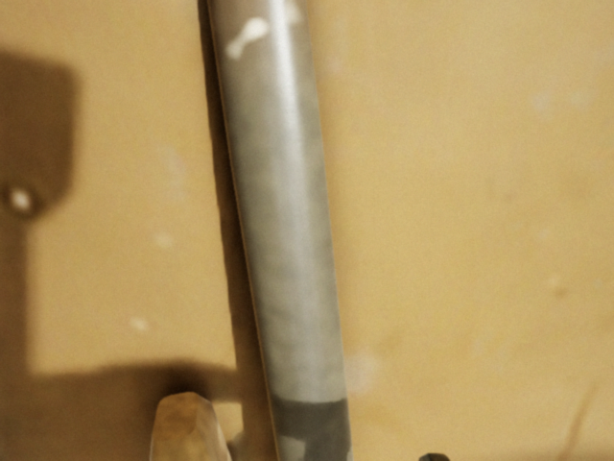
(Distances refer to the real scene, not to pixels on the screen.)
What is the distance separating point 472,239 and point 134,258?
3.14 inches

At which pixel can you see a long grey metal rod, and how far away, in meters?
(247, 39), 0.082 meters

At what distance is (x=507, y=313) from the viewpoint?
0.406 ft

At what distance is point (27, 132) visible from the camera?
0.095 meters

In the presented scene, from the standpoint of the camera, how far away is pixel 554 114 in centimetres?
10.1

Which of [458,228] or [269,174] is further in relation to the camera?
[458,228]

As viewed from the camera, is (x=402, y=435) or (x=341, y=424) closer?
(x=341, y=424)

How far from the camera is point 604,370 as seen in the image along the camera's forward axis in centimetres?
13.5

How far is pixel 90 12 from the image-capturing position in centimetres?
8.6

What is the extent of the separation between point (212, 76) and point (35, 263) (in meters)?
0.060

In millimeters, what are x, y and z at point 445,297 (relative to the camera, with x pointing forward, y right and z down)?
(120, 35, 17)

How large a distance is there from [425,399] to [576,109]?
8.5 cm

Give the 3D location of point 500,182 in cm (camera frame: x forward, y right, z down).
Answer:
(10.7, 4.4, -1.1)

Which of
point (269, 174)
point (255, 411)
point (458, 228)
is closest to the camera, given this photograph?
point (269, 174)

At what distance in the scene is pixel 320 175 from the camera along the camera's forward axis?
94 millimetres

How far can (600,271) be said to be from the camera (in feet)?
0.393

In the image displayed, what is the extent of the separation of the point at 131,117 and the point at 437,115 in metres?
0.063

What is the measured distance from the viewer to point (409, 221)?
110 mm
